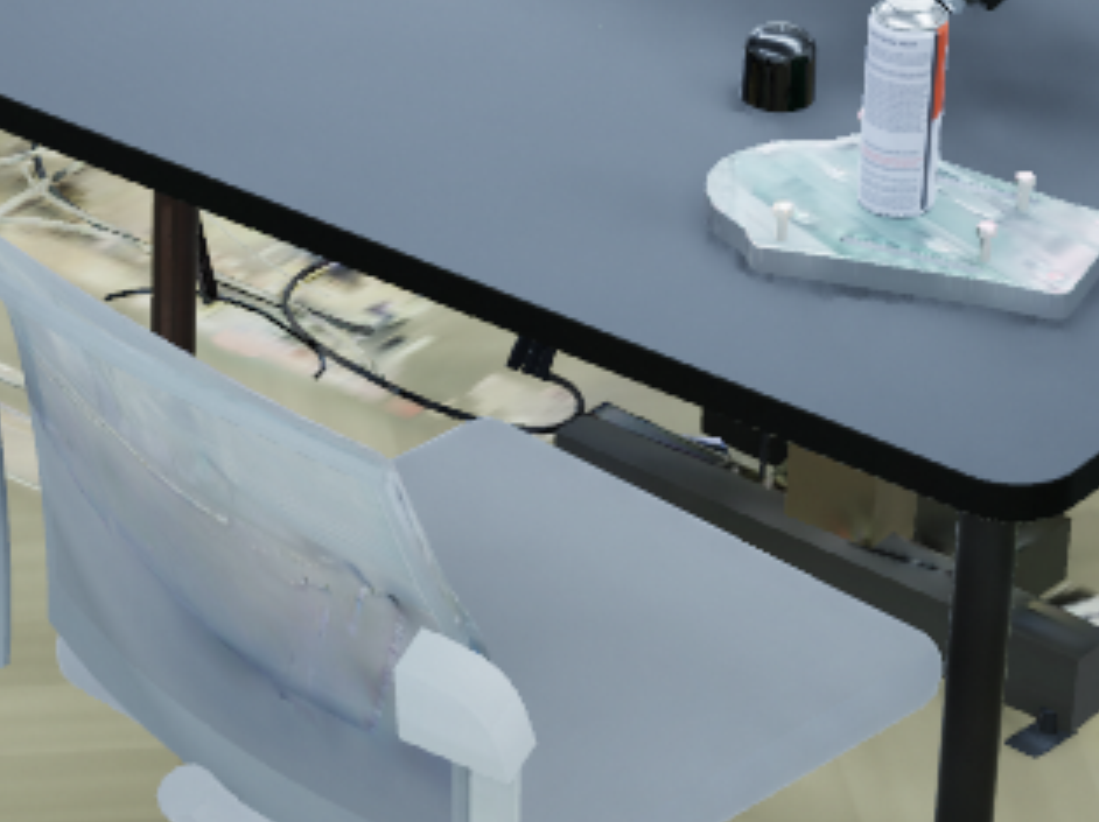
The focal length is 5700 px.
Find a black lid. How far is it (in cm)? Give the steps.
Location: (789, 47)
Opposite edges: (777, 20), (777, 111)
Size in pixels = 111 - 20 = 91 px
Real size: about 6.3 cm
Distance = focal length * real size / size in pixels = 5700 * 6.3 / 91 = 394.6 cm
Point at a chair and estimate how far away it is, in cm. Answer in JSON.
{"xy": [320, 582], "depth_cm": 360.4}
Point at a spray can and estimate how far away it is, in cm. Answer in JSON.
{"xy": [894, 183], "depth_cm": 381.2}
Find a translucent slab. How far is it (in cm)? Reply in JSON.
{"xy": [761, 215], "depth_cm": 382.2}
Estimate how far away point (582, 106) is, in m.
3.994
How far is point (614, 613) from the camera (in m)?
3.971
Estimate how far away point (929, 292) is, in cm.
377.4
